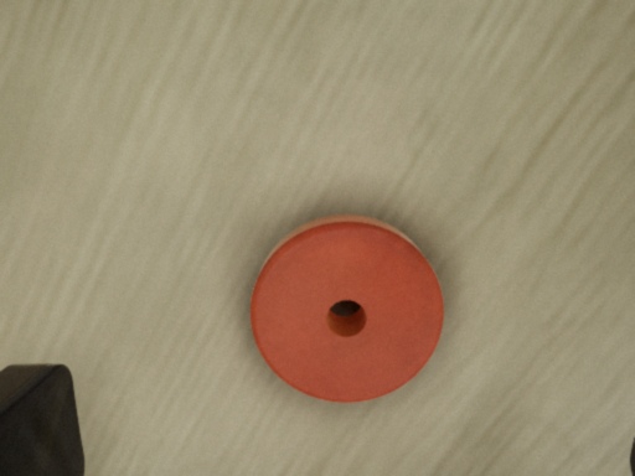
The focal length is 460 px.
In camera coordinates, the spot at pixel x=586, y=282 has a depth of 0.095m.
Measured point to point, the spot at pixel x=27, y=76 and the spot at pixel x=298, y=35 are 0.052m apart.
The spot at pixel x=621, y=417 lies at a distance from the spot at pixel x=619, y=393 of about 0.006m.
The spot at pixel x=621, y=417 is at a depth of 0.102m.
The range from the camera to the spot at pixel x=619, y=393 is 0.101m.
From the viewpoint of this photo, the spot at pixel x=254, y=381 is 0.102m away.
